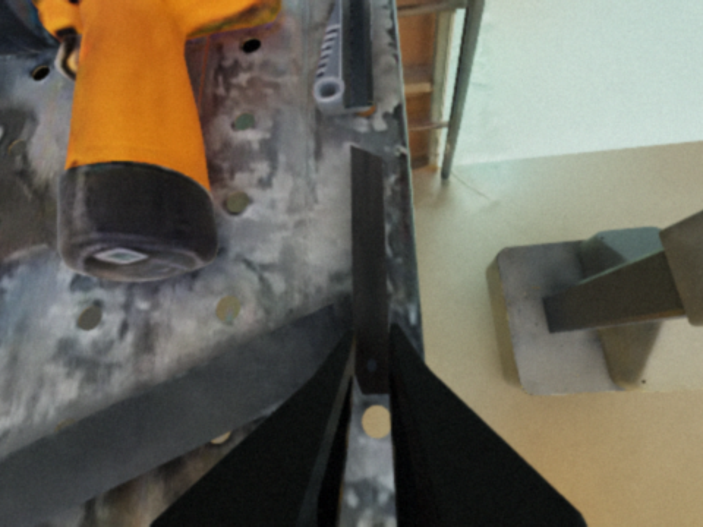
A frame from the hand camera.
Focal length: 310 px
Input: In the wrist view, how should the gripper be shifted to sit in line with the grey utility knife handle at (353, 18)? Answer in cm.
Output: 1.2 centimeters to the left and 11.3 centimeters up, roughly.
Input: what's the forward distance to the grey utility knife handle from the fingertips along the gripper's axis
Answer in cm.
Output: Approximately 13.8 centimeters.
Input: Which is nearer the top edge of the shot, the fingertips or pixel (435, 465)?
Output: The fingertips are closer to the top edge than pixel (435, 465).
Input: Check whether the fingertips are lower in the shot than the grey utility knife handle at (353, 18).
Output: Yes.
